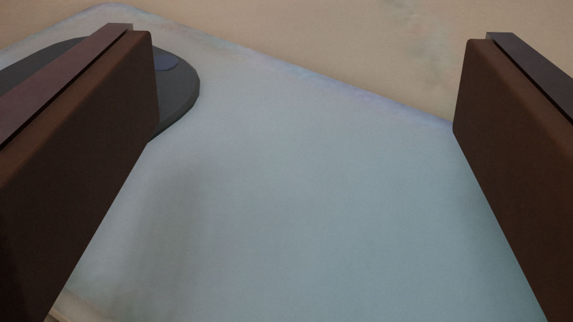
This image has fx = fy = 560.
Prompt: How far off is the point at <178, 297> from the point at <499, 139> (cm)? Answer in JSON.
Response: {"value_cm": 4.9}

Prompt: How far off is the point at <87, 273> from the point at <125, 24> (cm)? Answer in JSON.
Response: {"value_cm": 3.8}

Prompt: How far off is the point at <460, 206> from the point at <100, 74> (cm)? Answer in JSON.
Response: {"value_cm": 6.2}

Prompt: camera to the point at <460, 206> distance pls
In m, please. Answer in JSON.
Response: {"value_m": 0.095}

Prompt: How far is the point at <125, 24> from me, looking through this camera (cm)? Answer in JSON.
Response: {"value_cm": 8.3}

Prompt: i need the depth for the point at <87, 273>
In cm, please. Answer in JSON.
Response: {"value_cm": 8.4}

